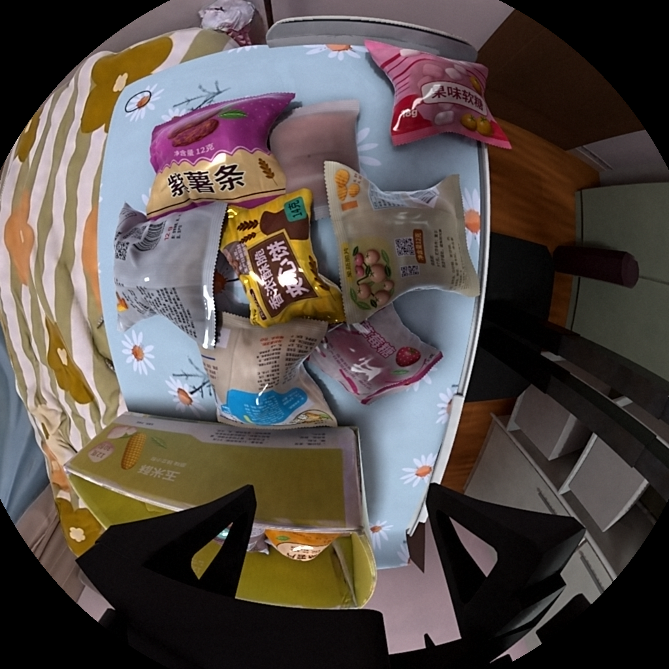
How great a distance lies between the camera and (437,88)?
11.6 centimetres

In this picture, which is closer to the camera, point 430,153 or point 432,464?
point 430,153

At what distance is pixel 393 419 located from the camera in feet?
0.830

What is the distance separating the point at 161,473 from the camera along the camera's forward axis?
0.159 meters

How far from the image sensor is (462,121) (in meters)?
0.140

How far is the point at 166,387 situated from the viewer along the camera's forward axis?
241 millimetres

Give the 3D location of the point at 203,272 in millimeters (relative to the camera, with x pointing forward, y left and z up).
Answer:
(166, 95, 45)

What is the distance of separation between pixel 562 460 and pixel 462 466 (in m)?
0.634

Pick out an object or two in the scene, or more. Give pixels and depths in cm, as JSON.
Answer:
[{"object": "pink candy bag", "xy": [419, 107], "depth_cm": 13.2}, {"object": "purple beige snack bag", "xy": [208, 140], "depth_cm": 12.1}, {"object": "grey white snack bag", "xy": [150, 274], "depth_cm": 12.8}]

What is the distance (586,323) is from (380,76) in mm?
1414

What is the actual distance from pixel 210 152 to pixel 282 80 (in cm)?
12.4

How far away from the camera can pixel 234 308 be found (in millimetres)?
217

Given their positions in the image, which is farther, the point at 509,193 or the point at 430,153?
the point at 509,193

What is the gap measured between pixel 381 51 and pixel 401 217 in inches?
6.56

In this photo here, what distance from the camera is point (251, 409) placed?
174 millimetres

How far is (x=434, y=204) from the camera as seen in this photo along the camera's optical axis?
13.3 cm

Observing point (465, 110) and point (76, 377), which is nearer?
point (465, 110)

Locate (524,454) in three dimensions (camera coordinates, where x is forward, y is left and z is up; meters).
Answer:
(0.831, -0.840, -0.530)
